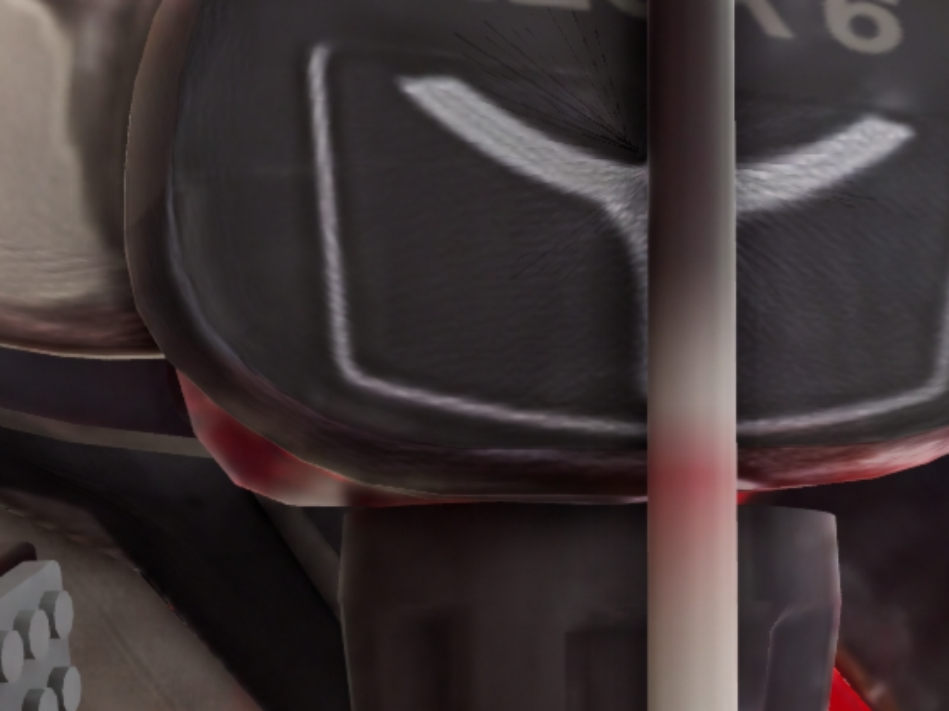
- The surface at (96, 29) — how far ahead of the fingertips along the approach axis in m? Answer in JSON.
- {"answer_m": 0.04}
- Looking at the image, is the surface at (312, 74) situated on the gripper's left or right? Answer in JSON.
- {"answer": "left"}
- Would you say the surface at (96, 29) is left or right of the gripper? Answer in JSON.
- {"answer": "left"}
